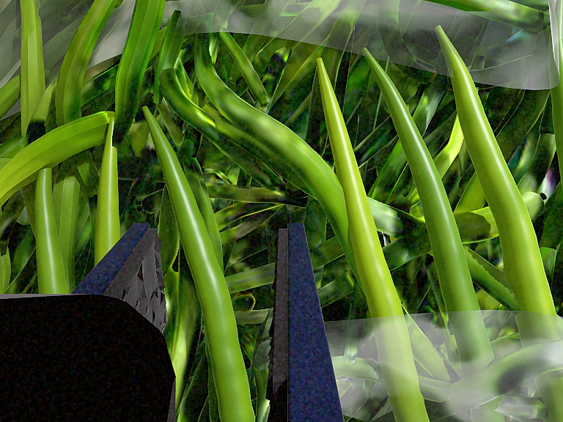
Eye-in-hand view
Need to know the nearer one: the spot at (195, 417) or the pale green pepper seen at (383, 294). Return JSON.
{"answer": "pale green pepper seen at (383, 294)"}
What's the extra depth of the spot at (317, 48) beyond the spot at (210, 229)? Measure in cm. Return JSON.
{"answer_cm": 4.3}
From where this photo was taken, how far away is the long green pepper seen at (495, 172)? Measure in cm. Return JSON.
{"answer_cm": 17.4}
